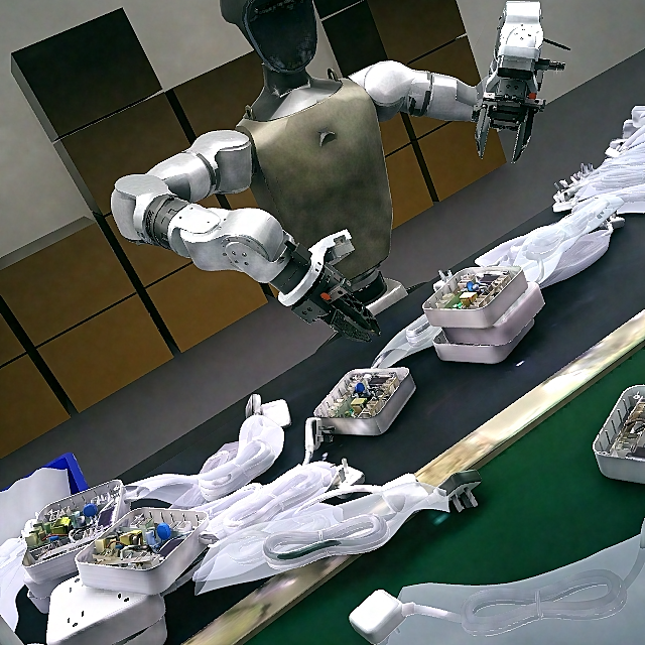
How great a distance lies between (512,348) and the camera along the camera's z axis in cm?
80.9

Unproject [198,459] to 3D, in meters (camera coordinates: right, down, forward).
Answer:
(-0.167, 0.184, 0.897)

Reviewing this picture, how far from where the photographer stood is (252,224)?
69.1cm

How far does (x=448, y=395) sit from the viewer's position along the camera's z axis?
2.571ft

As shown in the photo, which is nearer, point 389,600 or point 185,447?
point 389,600

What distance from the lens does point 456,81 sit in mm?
1034

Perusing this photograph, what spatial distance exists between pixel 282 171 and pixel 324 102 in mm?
119

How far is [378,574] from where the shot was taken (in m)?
0.586

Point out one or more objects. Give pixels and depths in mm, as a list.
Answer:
- white power strip (381, 391): 791 mm

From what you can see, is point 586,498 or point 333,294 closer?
point 586,498

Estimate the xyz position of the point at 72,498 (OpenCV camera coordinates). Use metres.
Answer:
(-0.286, 0.201, 0.762)

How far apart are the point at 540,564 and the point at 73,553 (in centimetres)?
45.1

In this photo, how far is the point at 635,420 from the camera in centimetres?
58.1

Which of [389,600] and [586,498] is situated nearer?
[389,600]

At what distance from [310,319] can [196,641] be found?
33.6 centimetres

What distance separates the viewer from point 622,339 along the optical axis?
735 millimetres

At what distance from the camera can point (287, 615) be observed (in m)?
0.588

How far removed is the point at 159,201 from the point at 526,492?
0.493 m
